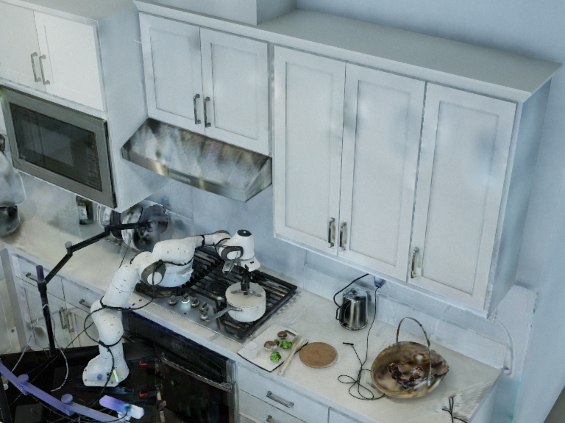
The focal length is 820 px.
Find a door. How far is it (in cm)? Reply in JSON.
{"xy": [173, 53], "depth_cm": 382.1}
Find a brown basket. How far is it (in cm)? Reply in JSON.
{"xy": [381, 378], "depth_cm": 382.4}
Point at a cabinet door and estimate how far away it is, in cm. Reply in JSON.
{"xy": [399, 106], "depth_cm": 322.6}
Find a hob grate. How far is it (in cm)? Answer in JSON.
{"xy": [193, 282], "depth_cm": 444.2}
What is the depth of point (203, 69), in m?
3.75
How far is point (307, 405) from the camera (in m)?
3.86
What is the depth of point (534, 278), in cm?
358.5
